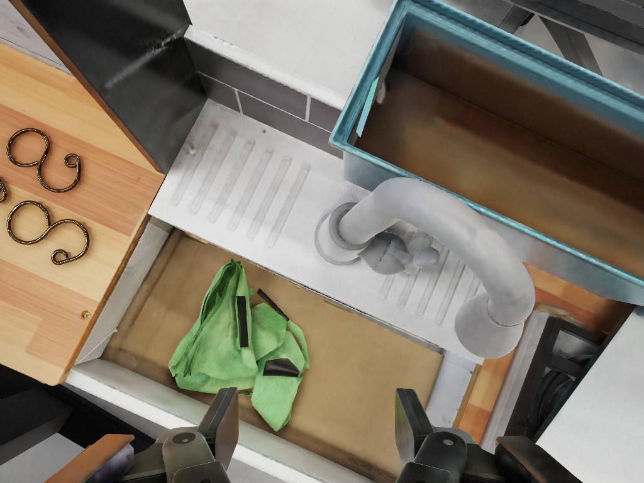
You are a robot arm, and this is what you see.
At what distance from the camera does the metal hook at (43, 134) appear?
Roughly 0.390 m.
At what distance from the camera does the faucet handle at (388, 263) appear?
Roughly 0.340 m.
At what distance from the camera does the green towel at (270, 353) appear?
Roughly 0.463 m.
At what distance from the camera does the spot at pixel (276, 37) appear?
Roughly 1.034 m.
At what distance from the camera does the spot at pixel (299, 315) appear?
Roughly 0.486 m.
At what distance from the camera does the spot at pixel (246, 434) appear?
Roughly 0.419 m.
